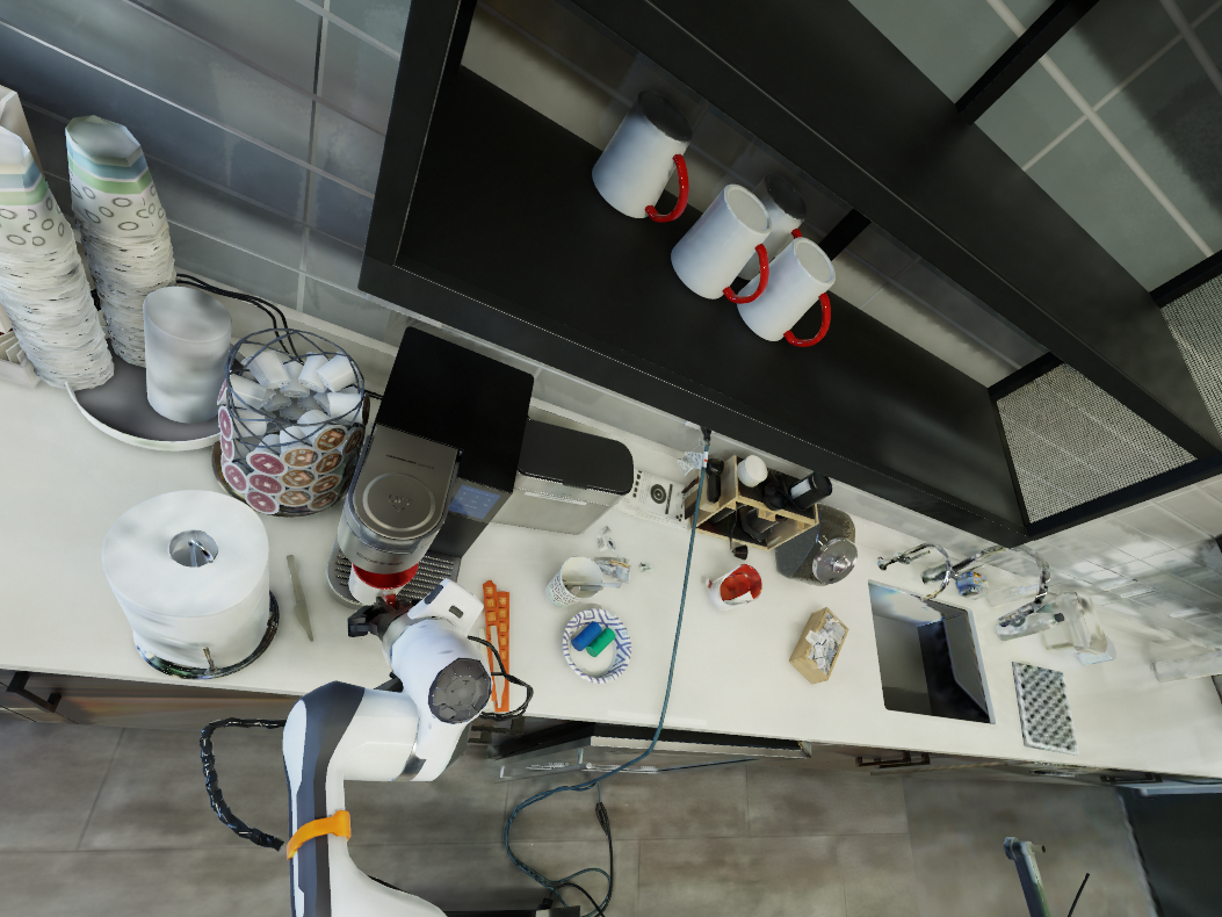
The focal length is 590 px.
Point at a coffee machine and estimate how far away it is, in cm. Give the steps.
Pixel: (441, 389)
Edge pixels: (400, 572), (479, 354)
Span in the image = sqrt((479 - 400)**2 + (572 - 354)**2) = 232 px
Real span ~ 35.7 cm
Depth = focal length * real span / span in the image = 590 * 35.7 / 232 = 90.8 cm
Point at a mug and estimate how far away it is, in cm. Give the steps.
Pixel: (643, 136)
Edge pixels: (612, 135), (687, 182)
Span in the image = sqrt((687 - 612)**2 + (182 - 135)**2) = 89 px
Real span ~ 10.6 cm
Depth = focal length * real span / span in the image = 590 * 10.6 / 89 = 70.3 cm
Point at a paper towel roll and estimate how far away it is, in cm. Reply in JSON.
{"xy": [209, 597], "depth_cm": 63.7}
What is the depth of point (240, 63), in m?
0.694
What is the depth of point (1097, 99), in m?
0.728
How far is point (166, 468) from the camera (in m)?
0.930
